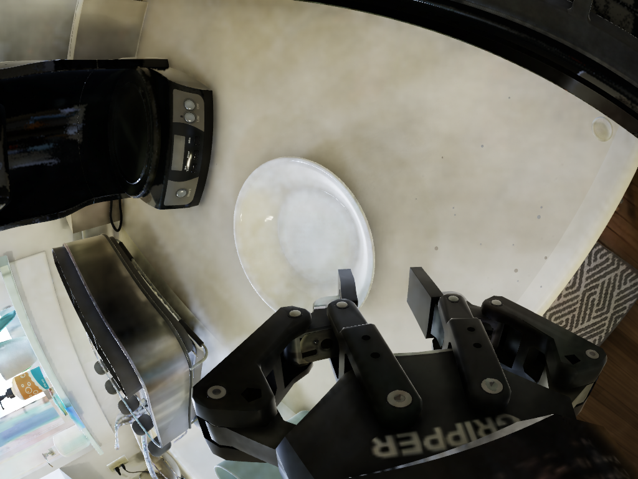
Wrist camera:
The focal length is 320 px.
<question>Depth of the black coffee maker seen at x=114, y=153 from the viewer in centimeters?</question>
<answer>37.3cm</answer>
<question>From where this photo was taken, how far away is the dish rack seen at x=167, y=364 in centimeters?</question>
<answer>35.1cm</answer>
<question>What's the depth of the orange soap bottle seen at x=37, y=377 in this frame in centimeters?</question>
<answer>53.6cm</answer>
<question>I want to know how far the pump soap bottle seen at x=70, y=439 is from the camera. Use centimeters.</question>
<answer>69.2cm</answer>
